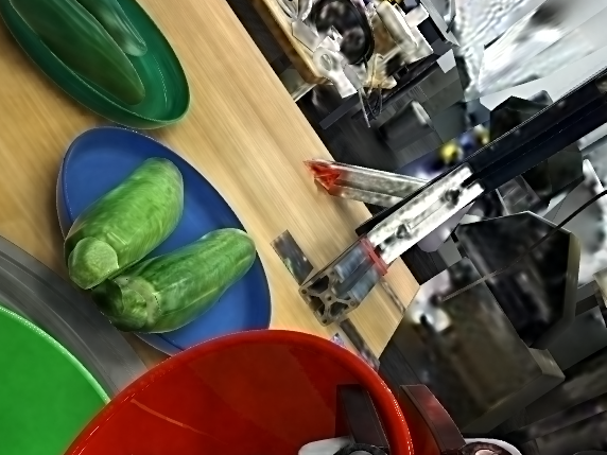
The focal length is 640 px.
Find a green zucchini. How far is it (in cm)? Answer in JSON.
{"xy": [217, 265], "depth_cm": 39.6}
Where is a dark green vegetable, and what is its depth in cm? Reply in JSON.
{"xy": [79, 53], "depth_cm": 44.0}
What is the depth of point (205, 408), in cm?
20.8
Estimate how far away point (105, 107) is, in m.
0.46
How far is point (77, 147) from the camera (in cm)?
41.4
